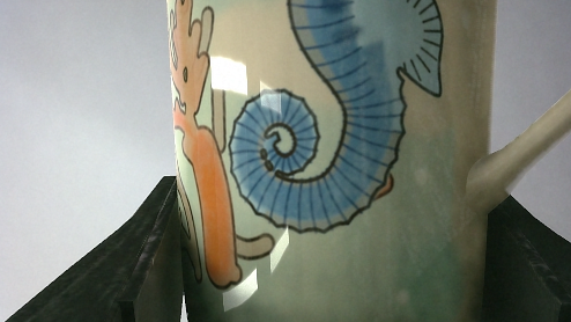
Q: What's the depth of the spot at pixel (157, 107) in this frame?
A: 578 millimeters
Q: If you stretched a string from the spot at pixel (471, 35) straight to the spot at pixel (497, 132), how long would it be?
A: 447 millimeters
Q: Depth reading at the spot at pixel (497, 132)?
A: 560 millimeters
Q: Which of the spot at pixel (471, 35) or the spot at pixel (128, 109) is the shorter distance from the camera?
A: the spot at pixel (471, 35)
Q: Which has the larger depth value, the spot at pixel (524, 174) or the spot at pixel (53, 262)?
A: the spot at pixel (53, 262)
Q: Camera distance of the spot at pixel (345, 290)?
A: 127 millimeters
